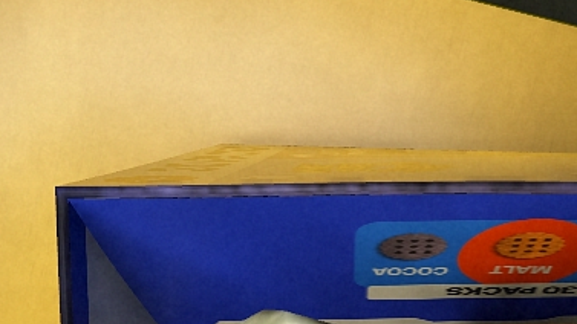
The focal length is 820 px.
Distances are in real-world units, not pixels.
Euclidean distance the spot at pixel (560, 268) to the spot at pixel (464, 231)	41 millimeters
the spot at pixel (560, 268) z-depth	250 millimeters
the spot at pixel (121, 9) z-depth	449 millimeters
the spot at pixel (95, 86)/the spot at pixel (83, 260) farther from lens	the spot at pixel (95, 86)
